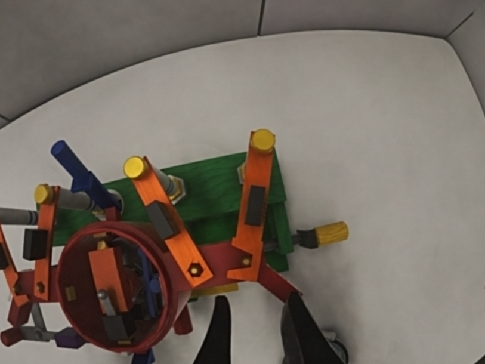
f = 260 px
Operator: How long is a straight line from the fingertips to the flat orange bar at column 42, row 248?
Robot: About 13 centimetres.
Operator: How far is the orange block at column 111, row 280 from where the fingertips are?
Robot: About 8 centimetres.
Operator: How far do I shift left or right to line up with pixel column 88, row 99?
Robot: 20 centimetres left.
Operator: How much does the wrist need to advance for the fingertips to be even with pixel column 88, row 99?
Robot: About 25 centimetres.
